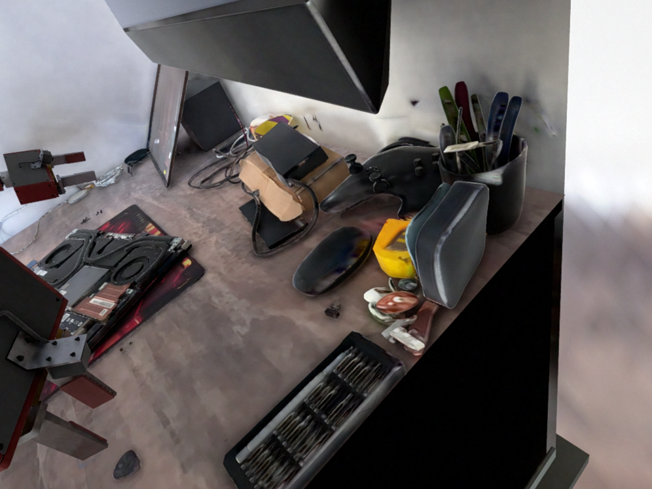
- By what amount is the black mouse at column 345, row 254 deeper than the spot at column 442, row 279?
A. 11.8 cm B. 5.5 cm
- A. 11.8 cm
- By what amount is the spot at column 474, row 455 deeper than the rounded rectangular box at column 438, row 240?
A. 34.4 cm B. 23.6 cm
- B. 23.6 cm
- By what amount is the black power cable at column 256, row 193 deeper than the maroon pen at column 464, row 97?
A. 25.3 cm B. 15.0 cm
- A. 25.3 cm
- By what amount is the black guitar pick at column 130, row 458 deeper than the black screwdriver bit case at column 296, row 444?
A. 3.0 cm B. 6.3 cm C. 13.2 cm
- B. 6.3 cm
